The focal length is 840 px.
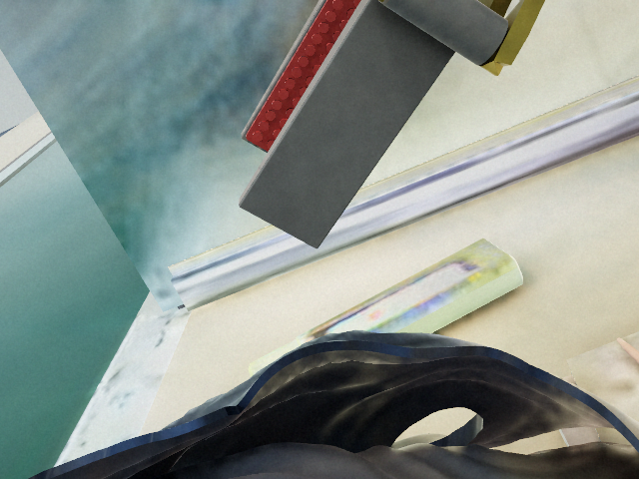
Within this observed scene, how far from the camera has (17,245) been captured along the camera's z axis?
677 mm

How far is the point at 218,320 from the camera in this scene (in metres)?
0.341

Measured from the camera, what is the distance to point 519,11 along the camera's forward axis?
0.559 ft

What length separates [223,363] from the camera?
304 millimetres

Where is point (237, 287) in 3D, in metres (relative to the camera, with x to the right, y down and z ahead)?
(-0.035, 0.021, 0.359)

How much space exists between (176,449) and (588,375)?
0.091 metres

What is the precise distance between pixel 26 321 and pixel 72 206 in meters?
0.267

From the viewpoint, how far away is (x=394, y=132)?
0.199 m

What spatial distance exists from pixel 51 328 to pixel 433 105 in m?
0.241

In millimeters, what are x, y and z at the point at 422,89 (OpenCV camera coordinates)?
(24, -35, 195)

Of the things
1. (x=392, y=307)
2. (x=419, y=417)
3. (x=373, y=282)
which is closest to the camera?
(x=419, y=417)

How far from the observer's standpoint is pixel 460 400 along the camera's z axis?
15.2cm

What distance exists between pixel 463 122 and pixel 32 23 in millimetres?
172

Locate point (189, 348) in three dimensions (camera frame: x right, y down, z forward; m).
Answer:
(-0.051, 0.043, 0.329)

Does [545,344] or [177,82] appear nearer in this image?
[545,344]

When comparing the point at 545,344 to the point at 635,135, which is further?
the point at 635,135

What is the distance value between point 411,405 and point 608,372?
0.046 m

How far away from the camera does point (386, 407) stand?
16.4 centimetres

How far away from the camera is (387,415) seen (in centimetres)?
16.6

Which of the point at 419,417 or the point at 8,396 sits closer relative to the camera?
the point at 419,417

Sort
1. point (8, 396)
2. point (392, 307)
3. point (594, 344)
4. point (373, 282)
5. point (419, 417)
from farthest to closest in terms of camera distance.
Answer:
point (8, 396) → point (373, 282) → point (392, 307) → point (594, 344) → point (419, 417)

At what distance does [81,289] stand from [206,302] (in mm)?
149

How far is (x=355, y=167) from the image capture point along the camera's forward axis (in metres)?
0.203
